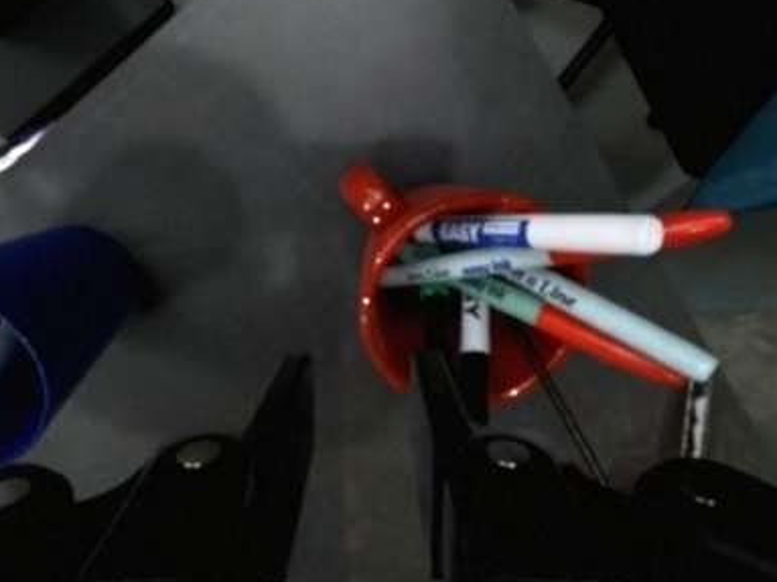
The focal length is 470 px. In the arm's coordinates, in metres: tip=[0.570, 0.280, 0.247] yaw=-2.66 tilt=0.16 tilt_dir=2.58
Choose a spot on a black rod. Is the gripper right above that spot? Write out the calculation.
Black rod: at (534, 361)
Where the gripper would land: (343, 223)
Offset right in the image: about 0.077 m
Offset up in the image: about -0.043 m
Image right, in the arm's axes = (cos(yaw), sin(yaw)) = (cos(-2.66), sin(-2.66)) = (-0.886, -0.463)
Image up, in the arm's axes = (-sin(yaw), cos(yaw)) = (0.463, -0.886)
Move = offset right * image right + offset up * image up = 0.077 * (-0.886, -0.463) + (-0.043) * (0.463, -0.886) = (-0.088, 0.002) m
Goal = tip + move = (0.570, 0.280) + (-0.088, 0.002) = (0.482, 0.282) m
Length of the move = sqrt((-0.088)^2 + 0.002^2) = 0.088 m
Lined up (within 0.02 m)? 0.088 >= 0.02, so no
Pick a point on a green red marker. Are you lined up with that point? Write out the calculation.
Green red marker: at (542, 319)
Where the gripper would land: (343, 223)
Offset right in the image: about 0.077 m
Offset up in the image: about -0.022 m
Image right, in the arm's axes = (cos(yaw), sin(yaw)) = (cos(-2.66), sin(-2.66)) = (-0.886, -0.463)
Image up, in the arm's axes = (-sin(yaw), cos(yaw)) = (0.463, -0.886)
Move = offset right * image right + offset up * image up = 0.077 * (-0.886, -0.463) + (-0.022) * (0.463, -0.886) = (-0.078, -0.016) m
Goal = tip + move = (0.570, 0.280) + (-0.078, -0.016) = (0.492, 0.264) m
Length of the move = sqrt((-0.078)^2 + (-0.016)^2) = 0.080 m
Lined up (within 0.02 m)? 0.080 >= 0.02, so no
